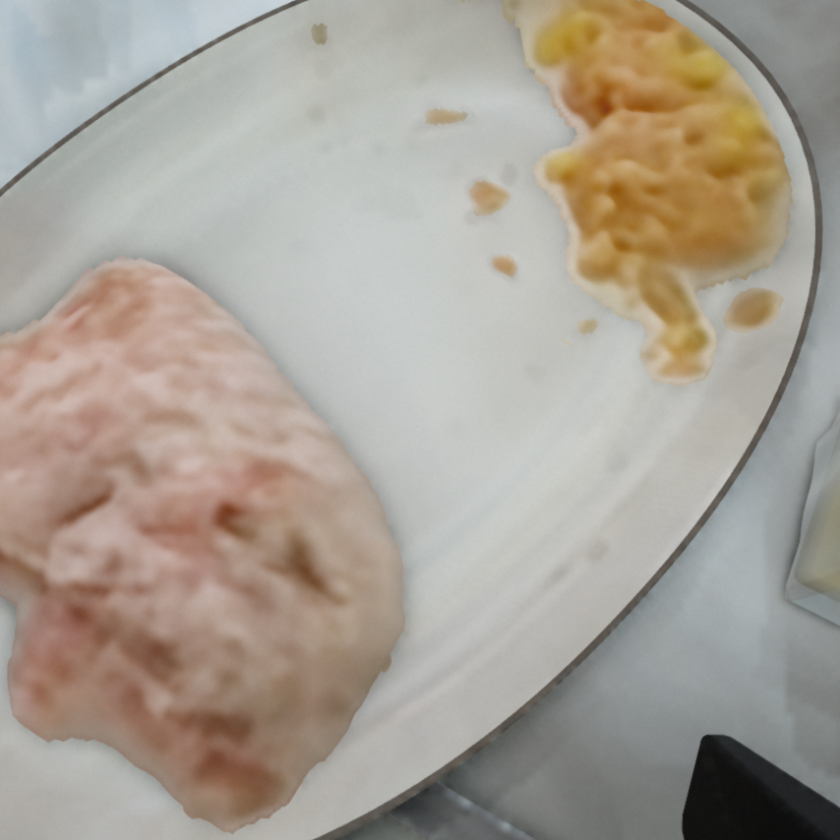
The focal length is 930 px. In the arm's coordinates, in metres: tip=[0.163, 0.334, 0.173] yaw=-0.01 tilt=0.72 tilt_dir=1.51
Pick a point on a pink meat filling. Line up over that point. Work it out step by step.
Pink meat filling: at (191, 494)
Going straight down, the gripper lands at: (286, 744)
Offset right in the image ≈ -0.028 m
Offset up in the image ≈ 0.056 m
Image right, in the arm's axes = (cos(yaw), sin(yaw)) = (cos(-0.01), sin(-0.01)) = (1.000, -0.010)
Image up, in the arm's axes = (-sin(yaw), cos(yaw)) = (0.010, 1.000)
Move = offset right × image right + offset up × image up = -0.028 × (1.000, -0.010) + 0.056 × (0.010, 1.000) = (-0.027, 0.056) m
Target = tip + move = (0.163, 0.334) + (-0.027, 0.056) = (0.136, 0.390) m
Length of the move = √((-0.027)² + 0.056²) = 0.062 m
Lined up before moving (within 0.02 m)? 0.062 ≥ 0.02, so no
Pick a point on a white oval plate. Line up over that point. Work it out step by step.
White oval plate: at (459, 302)
Going straight down, the gripper lands at: (286, 744)
Offset right in the image ≈ 0.043 m
Offset up in the image ≈ 0.125 m
Image right, in the arm's axes = (cos(yaw), sin(yaw)) = (cos(-0.01), sin(-0.01)) = (1.000, -0.010)
Image up, in the arm's axes = (-sin(yaw), cos(yaw)) = (0.010, 1.000)
Move = offset right × image right + offset up × image up = 0.043 × (1.000, -0.010) + 0.125 × (0.010, 1.000) = (0.044, 0.125) m
Target = tip + move = (0.163, 0.334) + (0.044, 0.125) = (0.207, 0.459) m
Length of the move = √(0.044² + 0.125²) = 0.133 m
Lined up before moving (within 0.02 m)? 0.133 ≥ 0.02, so no
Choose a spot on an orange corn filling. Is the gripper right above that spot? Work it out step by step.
Orange corn filling: at (638, 227)
Going straight down, the gripper lands at: (286, 744)
Offset right in the image ≈ 0.095 m
Offset up in the image ≈ 0.152 m
Image right, in the arm's axes = (cos(yaw), sin(yaw)) = (cos(-0.01), sin(-0.01)) = (1.000, -0.010)
Image up, in the arm's axes = (-sin(yaw), cos(yaw)) = (0.010, 1.000)
Move = offset right × image right + offset up × image up = 0.095 × (1.000, -0.010) + 0.152 × (0.010, 1.000) = (0.097, 0.151) m
Target = tip + move = (0.163, 0.334) + (0.097, 0.151) = (0.260, 0.485) m
Length of the move = √(0.097² + 0.151²) = 0.179 m
Lined up (within 0.02 m)? 0.179 ≥ 0.02, so no
